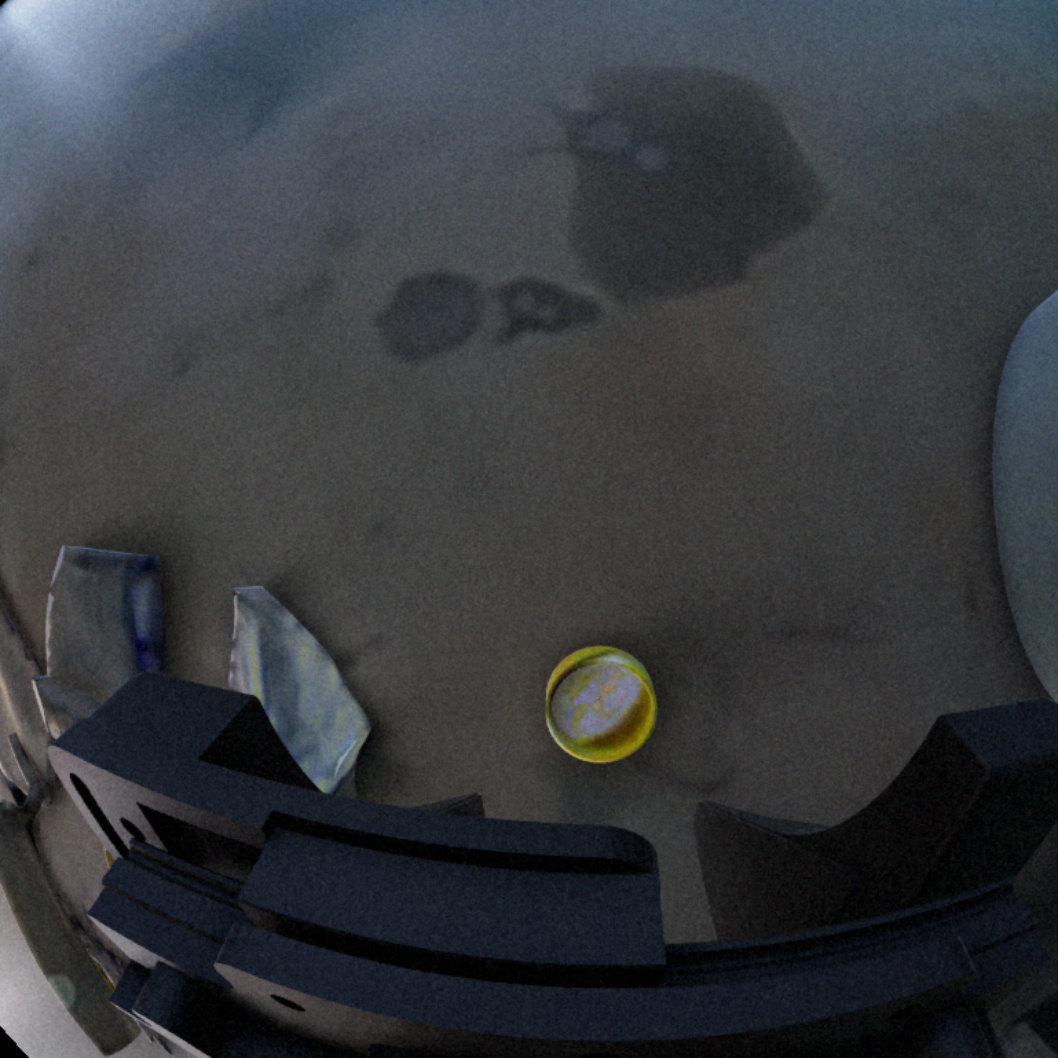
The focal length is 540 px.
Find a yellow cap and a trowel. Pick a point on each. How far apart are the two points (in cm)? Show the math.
Yellow cap: pixel (607, 727), depth ≈ 18.3 cm
Trowel: pixel (11, 681), depth ≈ 17.4 cm
Offset across the image ≈ 35.3 cm
Depth offset = 18.3 - 17.4 = 0.9 cm
Total distance = sqrt(offset across the image^2 + depth offset^2) = sqrt(35.3^2 + 0.9^2) = 35.3 cm
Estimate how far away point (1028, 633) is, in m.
0.18
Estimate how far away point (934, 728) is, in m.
0.05
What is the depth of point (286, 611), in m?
0.19
